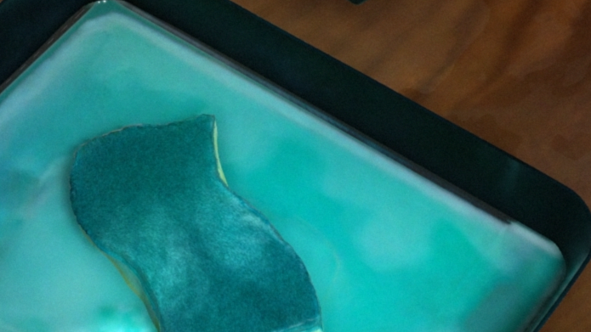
Operator: Work out how far the point at (458,230) is from the camera's viewpoint. Give it in centimeters.
Robot: Around 61.6 cm.
Operator: Can you tell how far the point at (328,278) is from the camera in centimeters?
Robot: Around 60.3 cm.
Operator: Which lies at a shorter distance from the camera: the point at (280,317) or the point at (36,80)?
Robot: The point at (280,317).
